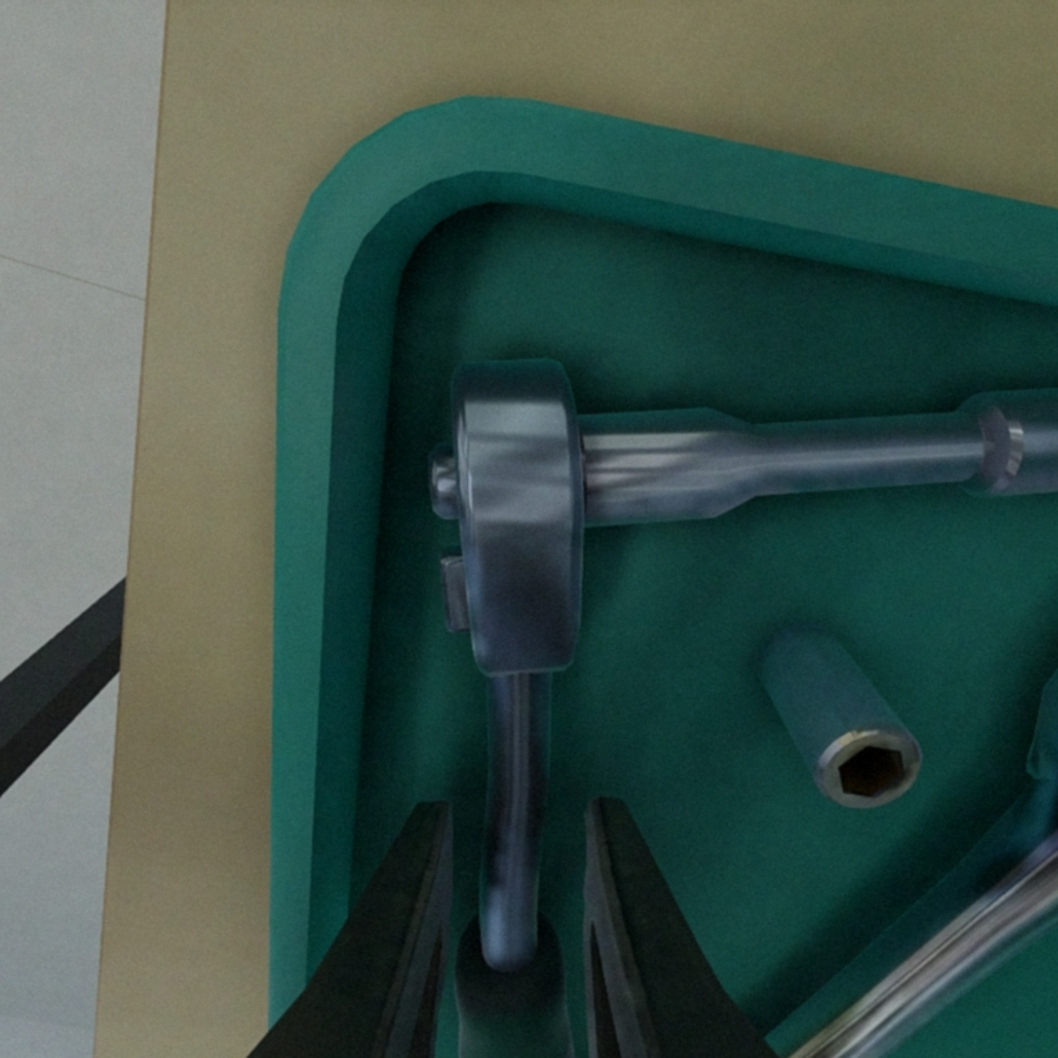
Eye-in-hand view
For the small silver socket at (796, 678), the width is 12 mm.
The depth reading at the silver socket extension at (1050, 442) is 69 mm.
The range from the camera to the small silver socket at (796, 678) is 84 mm.
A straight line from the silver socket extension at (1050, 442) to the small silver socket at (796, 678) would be 38 mm long.
